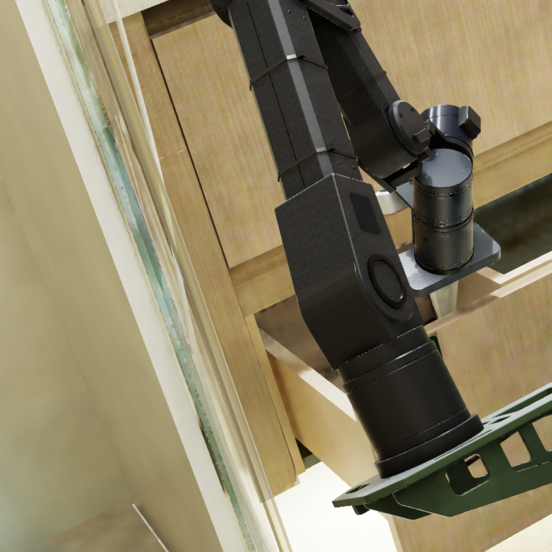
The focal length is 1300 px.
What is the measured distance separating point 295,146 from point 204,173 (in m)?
0.415

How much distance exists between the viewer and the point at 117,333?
1.517 metres

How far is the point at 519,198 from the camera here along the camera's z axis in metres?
2.161

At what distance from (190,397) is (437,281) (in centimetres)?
31.6

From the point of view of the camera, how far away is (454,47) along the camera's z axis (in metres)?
1.535

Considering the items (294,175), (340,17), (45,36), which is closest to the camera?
(294,175)

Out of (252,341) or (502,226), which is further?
(502,226)

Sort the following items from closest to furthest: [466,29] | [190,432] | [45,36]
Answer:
[45,36]
[190,432]
[466,29]

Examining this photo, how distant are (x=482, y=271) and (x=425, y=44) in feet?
0.954

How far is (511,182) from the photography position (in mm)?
1642

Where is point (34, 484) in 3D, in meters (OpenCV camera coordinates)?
(-0.376, 0.325, 2.021)

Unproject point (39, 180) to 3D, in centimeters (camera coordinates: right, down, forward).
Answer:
(-28.5, -11.5, 156.5)

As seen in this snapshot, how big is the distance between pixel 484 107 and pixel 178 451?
0.552 metres

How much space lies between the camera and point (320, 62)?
3.573ft

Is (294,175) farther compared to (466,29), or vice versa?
(466,29)

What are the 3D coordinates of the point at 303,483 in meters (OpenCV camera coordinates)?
(0.043, 0.321, 2.011)

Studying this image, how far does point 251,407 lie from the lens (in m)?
1.554

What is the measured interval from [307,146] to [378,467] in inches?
10.21

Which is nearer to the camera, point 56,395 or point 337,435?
point 337,435

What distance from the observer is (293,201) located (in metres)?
1.035

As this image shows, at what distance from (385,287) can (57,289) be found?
0.919 metres

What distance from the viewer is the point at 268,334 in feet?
5.561

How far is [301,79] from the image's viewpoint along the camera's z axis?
105.5 cm
